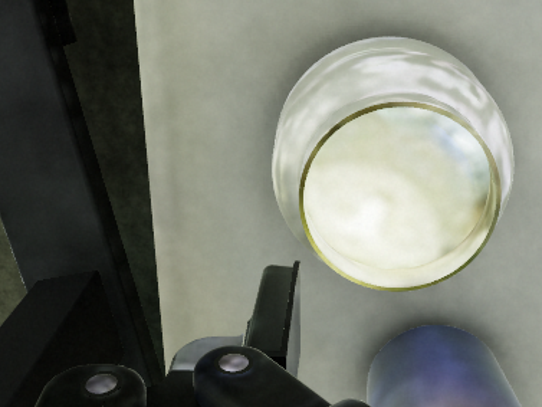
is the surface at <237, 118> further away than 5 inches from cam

Yes

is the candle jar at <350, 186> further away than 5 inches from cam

Yes

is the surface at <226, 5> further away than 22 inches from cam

No

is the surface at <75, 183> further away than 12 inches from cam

Yes

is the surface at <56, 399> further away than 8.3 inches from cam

No

